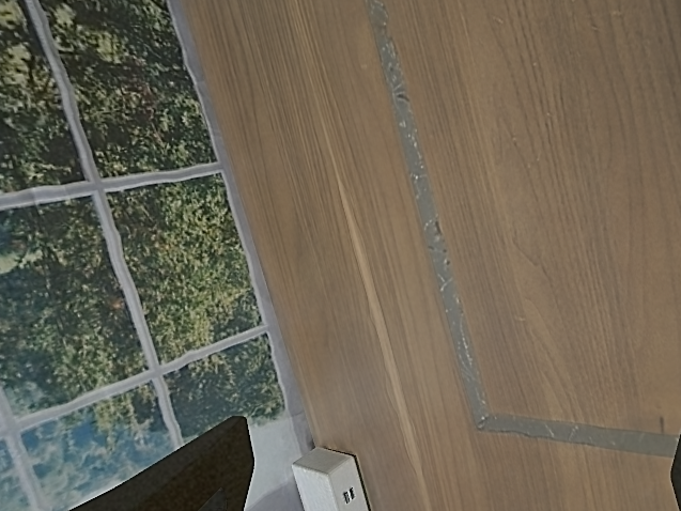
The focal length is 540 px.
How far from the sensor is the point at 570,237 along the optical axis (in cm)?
37.5

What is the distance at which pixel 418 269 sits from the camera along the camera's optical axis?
0.489m

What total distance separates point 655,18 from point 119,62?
0.509 m

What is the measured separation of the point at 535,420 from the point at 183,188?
0.442 meters

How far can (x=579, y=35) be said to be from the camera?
33.8cm

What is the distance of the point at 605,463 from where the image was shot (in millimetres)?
398

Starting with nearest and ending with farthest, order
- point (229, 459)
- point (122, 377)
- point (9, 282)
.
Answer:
point (229, 459), point (9, 282), point (122, 377)

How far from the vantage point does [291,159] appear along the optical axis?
1.896 feet

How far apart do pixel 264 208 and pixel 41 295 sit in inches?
9.07

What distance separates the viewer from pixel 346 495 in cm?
61.6

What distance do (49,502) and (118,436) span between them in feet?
0.255

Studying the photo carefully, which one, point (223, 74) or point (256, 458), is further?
point (256, 458)

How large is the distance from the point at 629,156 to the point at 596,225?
0.052 meters

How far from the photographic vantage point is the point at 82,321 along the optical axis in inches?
22.33

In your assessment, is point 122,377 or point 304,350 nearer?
point 122,377

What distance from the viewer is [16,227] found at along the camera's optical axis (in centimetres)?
54.0

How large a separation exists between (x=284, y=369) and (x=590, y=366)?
40.3cm

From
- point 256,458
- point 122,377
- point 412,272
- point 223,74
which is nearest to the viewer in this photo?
point 412,272

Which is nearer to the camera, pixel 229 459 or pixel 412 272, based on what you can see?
pixel 229 459

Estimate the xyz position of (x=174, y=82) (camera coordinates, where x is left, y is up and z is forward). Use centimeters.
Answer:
(17.8, 18.8, 63.2)

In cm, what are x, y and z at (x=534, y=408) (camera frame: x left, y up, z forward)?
(-16.5, -13.1, 43.5)

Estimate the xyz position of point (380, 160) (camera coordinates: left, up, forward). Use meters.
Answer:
(-0.038, 0.085, 0.490)

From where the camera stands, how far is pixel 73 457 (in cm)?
55.7
